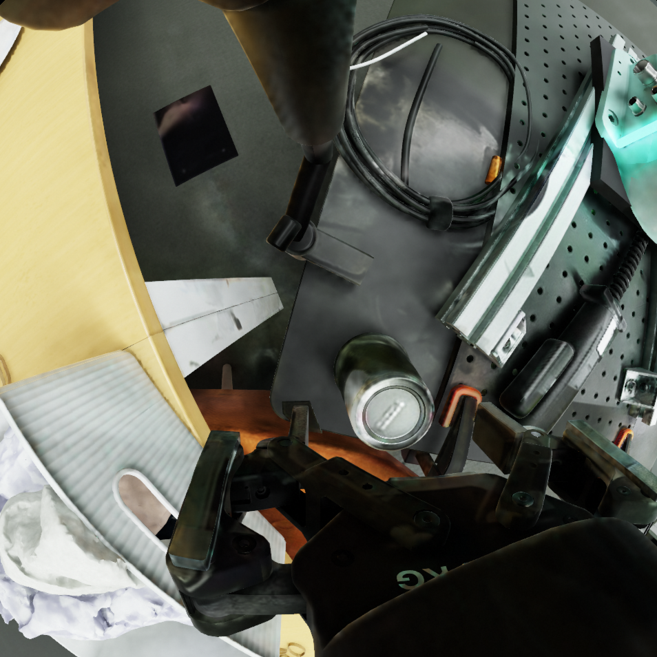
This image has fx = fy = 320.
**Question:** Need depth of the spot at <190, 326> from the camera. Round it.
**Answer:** Roughly 36 centimetres.

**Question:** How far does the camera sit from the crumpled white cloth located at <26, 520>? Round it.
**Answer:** 11 centimetres, roughly.

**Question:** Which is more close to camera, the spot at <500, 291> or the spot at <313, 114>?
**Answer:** The spot at <313, 114>, I think.

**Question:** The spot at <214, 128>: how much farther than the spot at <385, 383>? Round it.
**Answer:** It's 74 centimetres deeper.

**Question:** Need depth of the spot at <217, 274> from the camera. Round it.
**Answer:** Maybe 99 centimetres.

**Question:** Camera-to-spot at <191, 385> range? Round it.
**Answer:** Depth: 105 centimetres.

